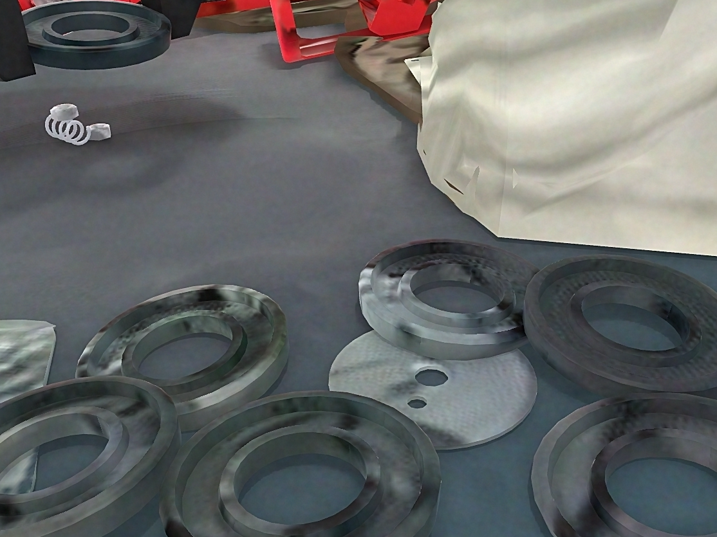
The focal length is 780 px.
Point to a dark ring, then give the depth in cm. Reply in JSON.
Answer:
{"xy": [47, 44], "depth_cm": 21.8}

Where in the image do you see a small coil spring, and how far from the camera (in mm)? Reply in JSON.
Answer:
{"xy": [60, 136], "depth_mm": 315}

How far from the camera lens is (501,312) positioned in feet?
0.594

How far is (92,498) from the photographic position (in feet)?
0.405

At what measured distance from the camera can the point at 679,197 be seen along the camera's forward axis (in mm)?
206

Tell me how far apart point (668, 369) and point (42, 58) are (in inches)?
7.16

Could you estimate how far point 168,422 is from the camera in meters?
0.140

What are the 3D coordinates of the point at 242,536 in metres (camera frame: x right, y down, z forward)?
(-0.019, 0.043, 0.123)

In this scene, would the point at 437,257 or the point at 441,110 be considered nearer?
the point at 437,257

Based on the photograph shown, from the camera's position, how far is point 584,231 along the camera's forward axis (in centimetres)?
21.7

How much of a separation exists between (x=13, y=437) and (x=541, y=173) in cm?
14.4

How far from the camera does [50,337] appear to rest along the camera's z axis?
7.22 inches

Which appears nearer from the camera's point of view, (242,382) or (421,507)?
(421,507)

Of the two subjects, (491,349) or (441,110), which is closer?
(491,349)

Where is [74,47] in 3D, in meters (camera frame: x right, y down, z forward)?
(-0.080, -0.062, 0.217)

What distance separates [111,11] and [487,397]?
180 mm

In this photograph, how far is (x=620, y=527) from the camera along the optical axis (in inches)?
5.01

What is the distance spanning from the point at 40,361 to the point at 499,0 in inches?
5.41

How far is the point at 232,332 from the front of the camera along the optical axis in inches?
6.89
